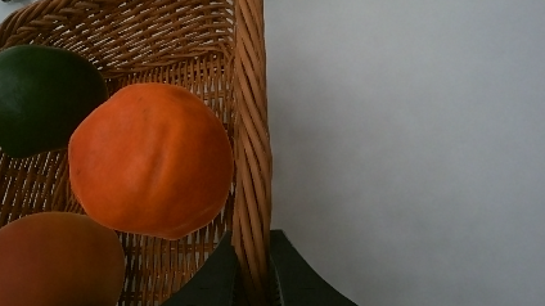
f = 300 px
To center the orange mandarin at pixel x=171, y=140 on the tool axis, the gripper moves 31 millimeters left and 43 millimeters up.
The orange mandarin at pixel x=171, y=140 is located 53 millimeters from the end effector's fingertips.
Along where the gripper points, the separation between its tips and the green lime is 62 millimeters.
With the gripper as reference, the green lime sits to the left.
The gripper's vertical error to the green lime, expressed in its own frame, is 57 millimeters up.
